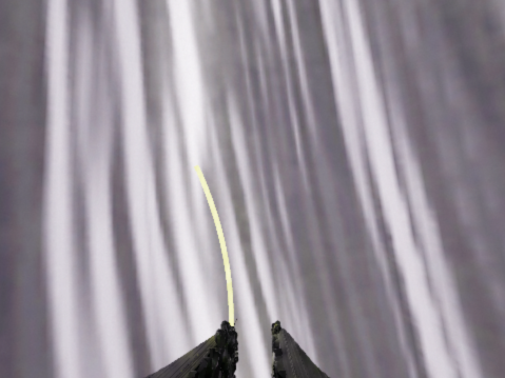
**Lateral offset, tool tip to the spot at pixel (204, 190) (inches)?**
left: 1.9 inches

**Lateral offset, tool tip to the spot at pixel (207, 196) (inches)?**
left: 1.8 inches

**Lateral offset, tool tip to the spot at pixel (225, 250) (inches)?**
left: 1.2 inches

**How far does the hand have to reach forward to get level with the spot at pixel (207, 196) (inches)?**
3.3 inches

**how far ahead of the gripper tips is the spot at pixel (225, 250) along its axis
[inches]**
3.1 inches

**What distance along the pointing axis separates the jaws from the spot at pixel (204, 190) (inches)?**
3.3 inches

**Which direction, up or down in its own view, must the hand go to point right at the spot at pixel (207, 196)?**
up

